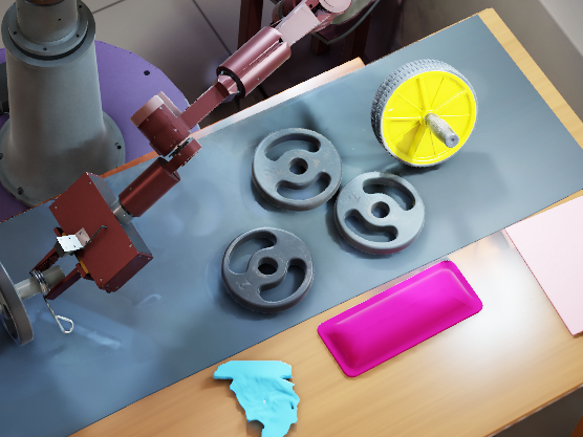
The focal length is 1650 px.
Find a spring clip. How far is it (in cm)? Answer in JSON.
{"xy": [35, 274], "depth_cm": 246.7}
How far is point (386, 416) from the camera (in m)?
2.491
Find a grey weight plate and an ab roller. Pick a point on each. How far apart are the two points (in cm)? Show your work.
Grey weight plate: pixel (413, 217), depth ≈ 263.1 cm
Ab roller: pixel (422, 102), depth ≈ 262.6 cm
Gap in the image plane ≈ 18.4 cm
Depth gap = 263.1 - 262.6 = 0.5 cm
Total distance = √(gap in the image plane² + depth gap²) = √(18.4² + 0.5²) = 18.4 cm
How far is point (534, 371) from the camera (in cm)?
253.9
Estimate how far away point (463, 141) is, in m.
2.669
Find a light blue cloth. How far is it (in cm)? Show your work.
Location: (273, 407)
Edge pixels: (243, 360), (290, 425)
Apparent size = √((290 - 243)² + (425 - 360)²) = 80 px
Real size ≈ 12.5 cm
Depth = focal length × real size / apparent size = 1650 × 12.5 / 80 = 257.8 cm
